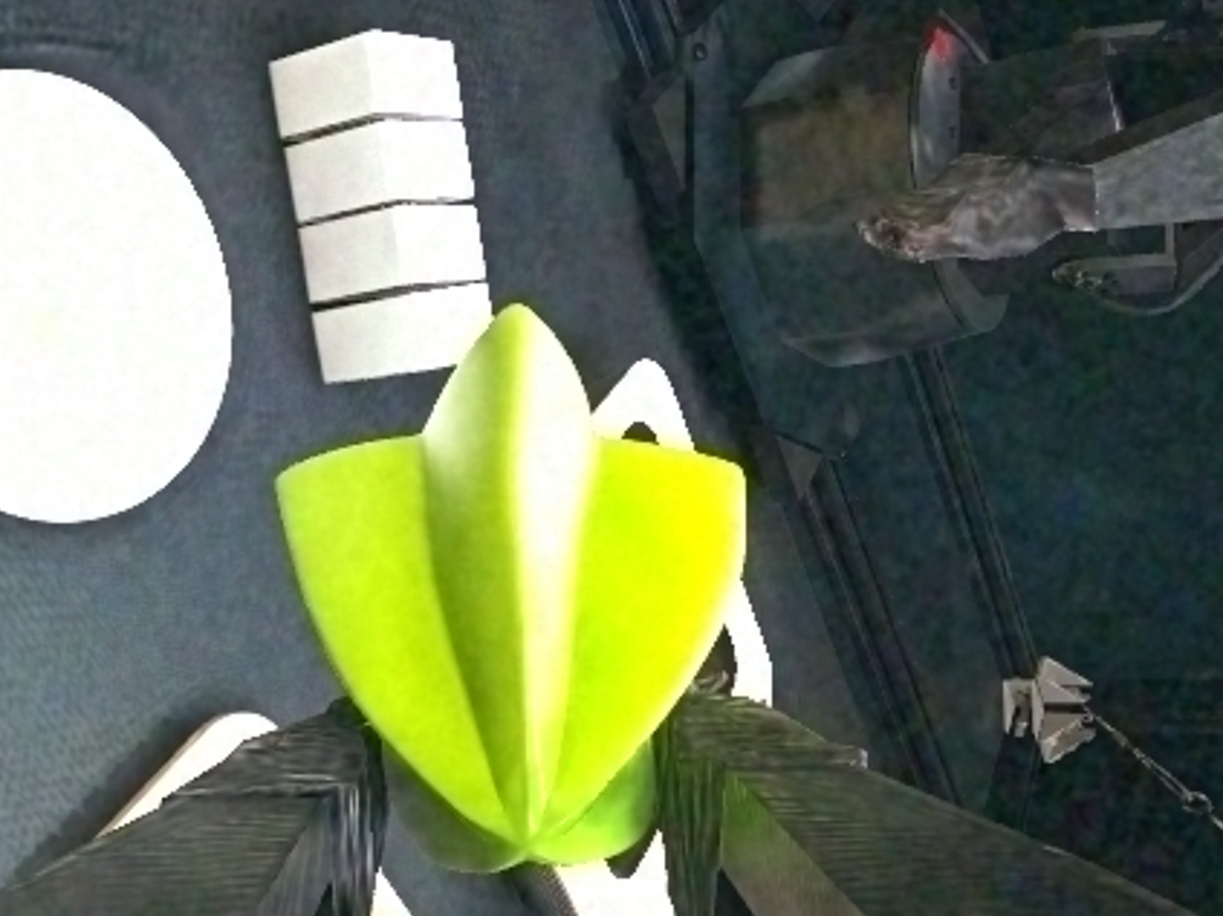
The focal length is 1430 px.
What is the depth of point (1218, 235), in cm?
52.8
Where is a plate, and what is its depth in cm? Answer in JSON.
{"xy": [82, 359], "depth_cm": 32.9}
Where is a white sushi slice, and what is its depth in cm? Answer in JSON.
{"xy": [362, 252], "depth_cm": 38.4}
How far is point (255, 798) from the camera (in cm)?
11.1
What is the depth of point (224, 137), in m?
0.378
